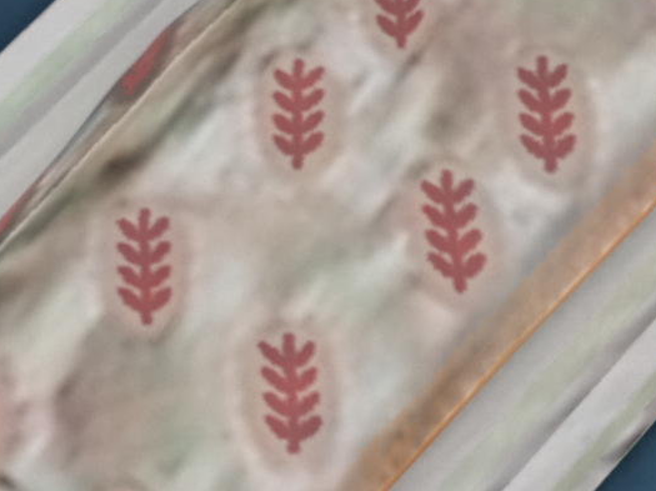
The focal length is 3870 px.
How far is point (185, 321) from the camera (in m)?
0.592
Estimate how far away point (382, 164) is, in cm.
60.9
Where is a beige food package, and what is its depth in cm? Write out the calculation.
Position in the image: (193, 260)
Edges: (145, 46), (494, 374)
Span in pixels = √((494 - 145)² + (374 - 46)²) = 479 px
Actual span ≈ 7.9 cm
Distance from the camera = focal length × actual span / span in pixels = 3870 × 7.9 / 479 = 63.8 cm
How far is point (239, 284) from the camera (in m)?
0.595
